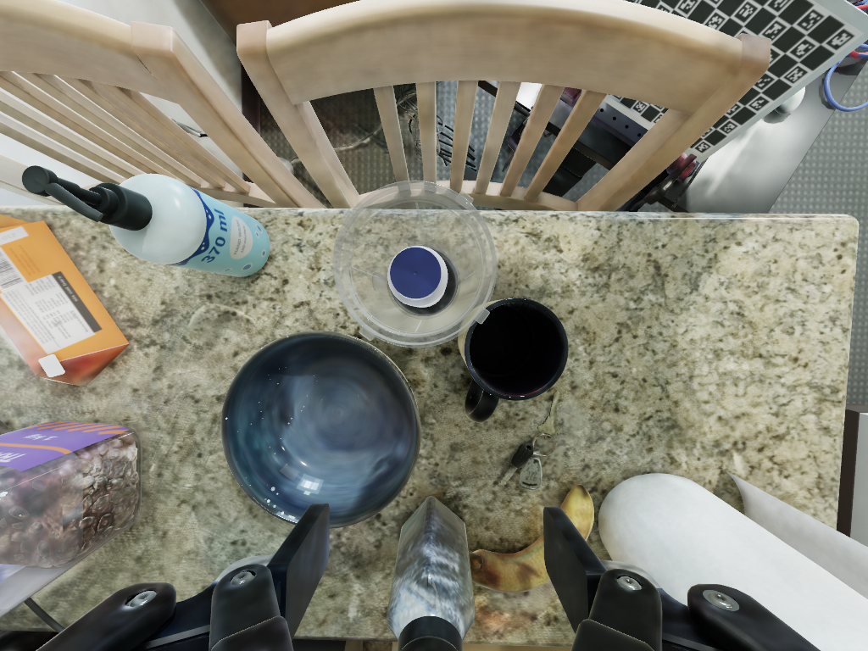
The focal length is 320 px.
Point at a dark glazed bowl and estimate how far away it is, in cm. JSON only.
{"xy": [299, 418], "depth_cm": 35.1}
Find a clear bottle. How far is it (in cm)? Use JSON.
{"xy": [425, 580], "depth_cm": 25.0}
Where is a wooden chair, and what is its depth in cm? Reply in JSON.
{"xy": [684, 70], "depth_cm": 28.7}
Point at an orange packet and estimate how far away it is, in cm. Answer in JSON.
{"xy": [72, 347], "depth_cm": 33.4}
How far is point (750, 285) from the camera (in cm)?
34.7
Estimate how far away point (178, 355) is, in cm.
36.0
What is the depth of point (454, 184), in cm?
55.5
